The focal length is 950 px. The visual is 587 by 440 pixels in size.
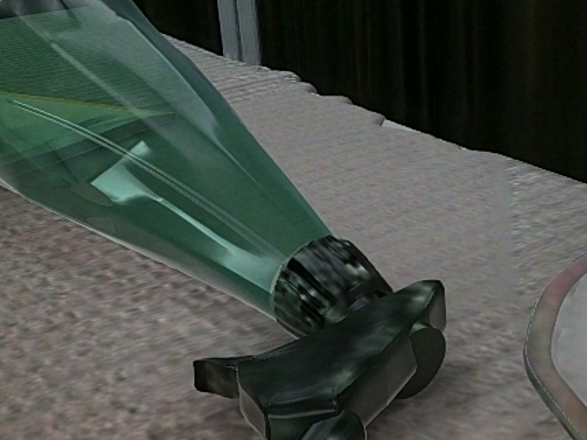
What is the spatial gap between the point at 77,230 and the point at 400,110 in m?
0.490

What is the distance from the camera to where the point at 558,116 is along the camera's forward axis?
0.673 metres

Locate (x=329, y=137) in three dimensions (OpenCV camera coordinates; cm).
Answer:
(1.8, -4.2, 47.7)

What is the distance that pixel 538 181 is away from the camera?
1.298ft

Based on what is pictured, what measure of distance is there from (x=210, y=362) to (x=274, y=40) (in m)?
0.765

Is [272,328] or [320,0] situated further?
[320,0]

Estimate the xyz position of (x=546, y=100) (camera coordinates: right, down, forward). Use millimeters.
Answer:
(182, -86, 681)

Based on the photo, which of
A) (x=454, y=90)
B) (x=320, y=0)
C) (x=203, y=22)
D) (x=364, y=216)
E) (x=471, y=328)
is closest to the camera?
(x=471, y=328)

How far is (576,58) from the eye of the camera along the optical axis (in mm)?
646

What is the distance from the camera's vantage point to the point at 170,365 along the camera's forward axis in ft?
0.908

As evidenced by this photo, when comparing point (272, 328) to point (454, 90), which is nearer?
point (272, 328)

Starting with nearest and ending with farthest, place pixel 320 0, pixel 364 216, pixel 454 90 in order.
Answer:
pixel 364 216
pixel 454 90
pixel 320 0

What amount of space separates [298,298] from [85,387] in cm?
6.7

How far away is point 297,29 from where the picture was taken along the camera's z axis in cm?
93.6

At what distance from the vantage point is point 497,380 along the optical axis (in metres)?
0.255

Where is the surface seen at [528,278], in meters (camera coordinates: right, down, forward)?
(0.078, 0.019, 0.312)

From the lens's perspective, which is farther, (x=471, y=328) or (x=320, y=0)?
(x=320, y=0)

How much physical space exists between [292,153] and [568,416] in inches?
13.24

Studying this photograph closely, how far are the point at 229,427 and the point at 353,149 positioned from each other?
0.232 meters

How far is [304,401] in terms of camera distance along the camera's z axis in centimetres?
21.1

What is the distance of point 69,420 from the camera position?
25.4 cm

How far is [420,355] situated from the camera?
245mm

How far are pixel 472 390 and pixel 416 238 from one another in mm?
105
